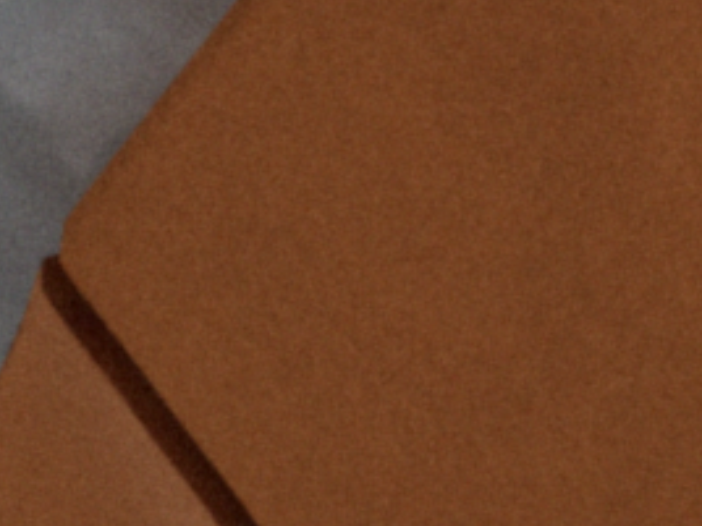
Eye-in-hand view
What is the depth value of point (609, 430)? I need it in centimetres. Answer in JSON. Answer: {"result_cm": 34.1}
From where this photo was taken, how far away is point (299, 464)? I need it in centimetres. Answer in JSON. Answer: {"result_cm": 37.7}
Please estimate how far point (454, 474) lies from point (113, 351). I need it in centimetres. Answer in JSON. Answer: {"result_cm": 8.1}
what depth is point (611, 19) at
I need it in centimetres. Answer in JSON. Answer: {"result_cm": 33.3}
